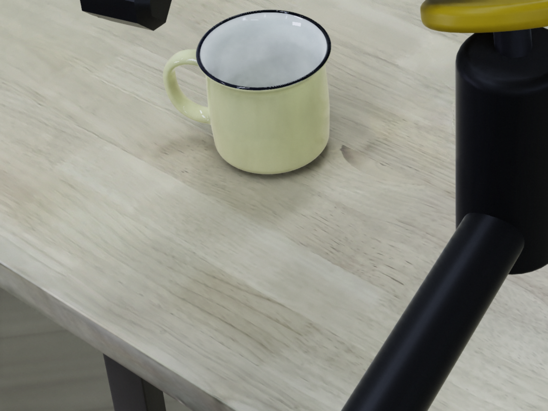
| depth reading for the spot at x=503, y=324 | 102.7 cm. |
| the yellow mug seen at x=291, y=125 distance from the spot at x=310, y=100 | 2.2 cm. |
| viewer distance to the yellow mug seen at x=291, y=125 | 112.2 cm. |
